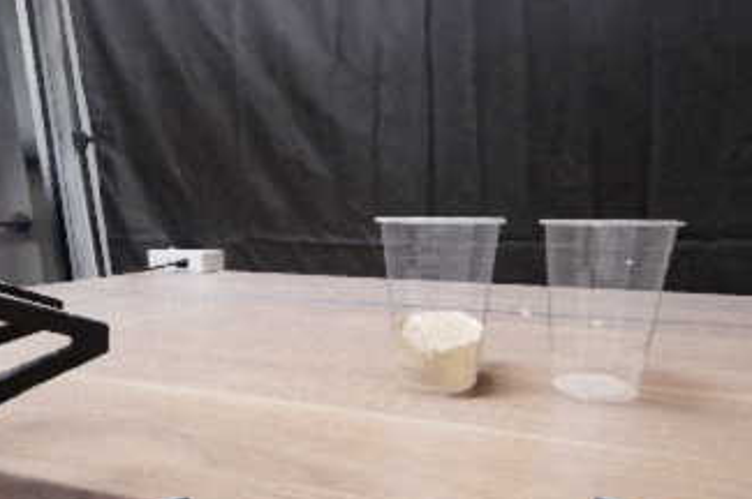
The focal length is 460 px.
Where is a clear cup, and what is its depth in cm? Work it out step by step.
Pixel: (431, 319)
Endpoints: (440, 217), (440, 392)
Size in pixels = 392 - 217 = 175 px
Real size ~ 12.4 cm
Distance from the camera = focal length * real size / size in pixels = 460 * 12.4 / 175 = 32.6 cm
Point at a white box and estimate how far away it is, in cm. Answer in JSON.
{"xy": [181, 264], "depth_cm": 96.1}
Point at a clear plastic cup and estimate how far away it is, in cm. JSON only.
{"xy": [593, 289], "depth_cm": 29.9}
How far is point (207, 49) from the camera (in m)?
0.93
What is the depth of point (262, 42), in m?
0.90
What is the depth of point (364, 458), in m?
0.24
